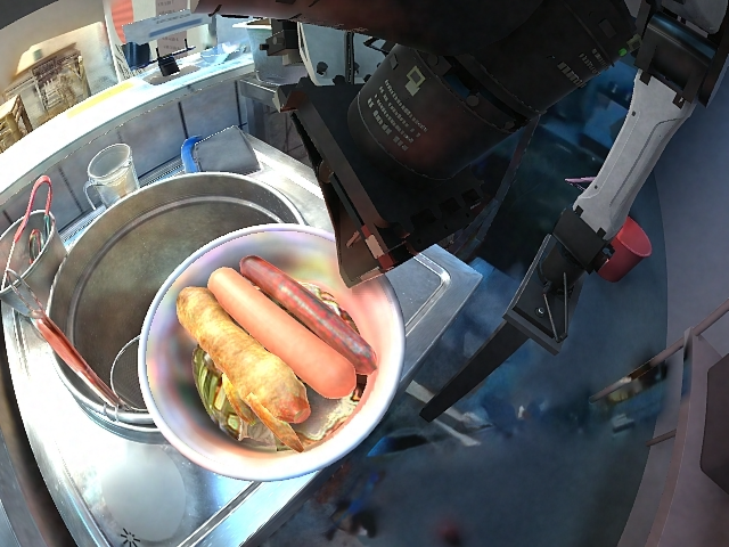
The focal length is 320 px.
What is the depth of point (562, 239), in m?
0.37
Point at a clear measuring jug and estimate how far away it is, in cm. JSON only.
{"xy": [115, 168], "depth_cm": 45.0}
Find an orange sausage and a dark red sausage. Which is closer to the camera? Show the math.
Orange sausage: pixel (329, 370), depth ≈ 16.4 cm
Dark red sausage: pixel (326, 328), depth ≈ 18.9 cm
Depths: 16.4 < 18.9
Answer: orange sausage
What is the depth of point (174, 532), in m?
0.22
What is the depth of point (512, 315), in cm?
41.0
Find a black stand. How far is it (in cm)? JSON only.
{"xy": [169, 23], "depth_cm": 49.0}
